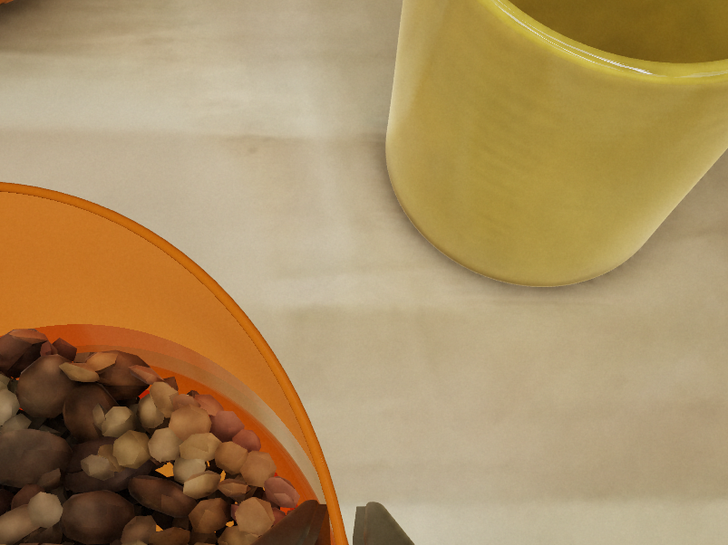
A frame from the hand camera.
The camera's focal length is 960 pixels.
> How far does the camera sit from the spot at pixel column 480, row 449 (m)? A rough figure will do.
0.24
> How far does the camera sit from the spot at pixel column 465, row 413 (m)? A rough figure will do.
0.25
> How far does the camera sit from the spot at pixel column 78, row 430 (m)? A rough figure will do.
0.14
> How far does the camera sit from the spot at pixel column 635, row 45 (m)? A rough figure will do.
0.27
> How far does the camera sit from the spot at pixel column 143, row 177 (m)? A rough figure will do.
0.27
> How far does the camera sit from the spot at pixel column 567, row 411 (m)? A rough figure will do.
0.25
